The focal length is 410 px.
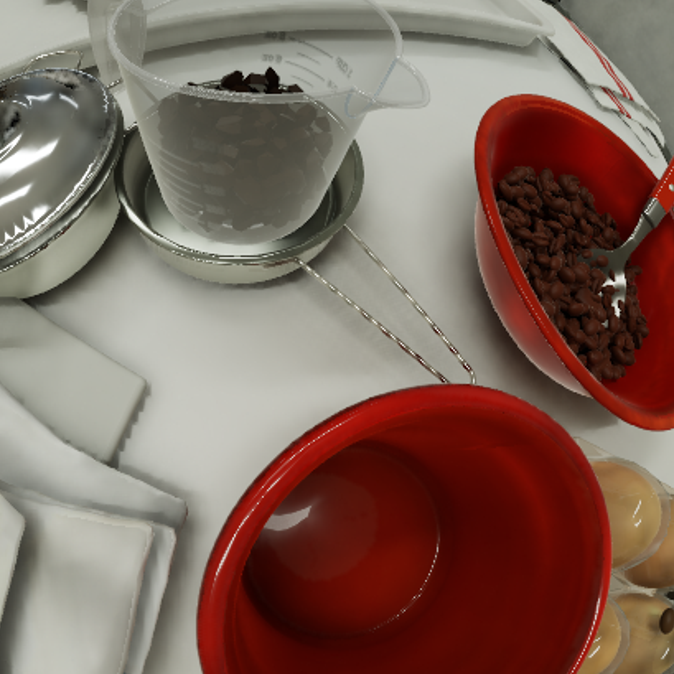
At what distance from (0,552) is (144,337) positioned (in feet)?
0.298

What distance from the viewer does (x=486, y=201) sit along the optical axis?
0.124 metres

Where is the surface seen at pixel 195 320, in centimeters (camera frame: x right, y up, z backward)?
(-5.2, 0.6, -14.5)

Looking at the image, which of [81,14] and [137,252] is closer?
[137,252]

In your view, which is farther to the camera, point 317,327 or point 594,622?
point 317,327

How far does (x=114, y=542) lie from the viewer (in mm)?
88

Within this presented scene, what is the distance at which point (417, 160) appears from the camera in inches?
7.71

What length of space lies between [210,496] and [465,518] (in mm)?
89

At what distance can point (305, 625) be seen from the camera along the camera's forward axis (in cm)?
12.0

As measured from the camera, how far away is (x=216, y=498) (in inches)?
5.08

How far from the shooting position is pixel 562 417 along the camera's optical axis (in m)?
0.173

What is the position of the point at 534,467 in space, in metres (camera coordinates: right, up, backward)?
(0.048, -0.031, -0.087)

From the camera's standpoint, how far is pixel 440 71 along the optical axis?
0.758 feet

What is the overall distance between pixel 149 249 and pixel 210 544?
0.114m

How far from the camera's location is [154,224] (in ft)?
0.494

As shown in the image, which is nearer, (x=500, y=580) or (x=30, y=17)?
(x=500, y=580)

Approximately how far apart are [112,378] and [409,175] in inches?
6.37
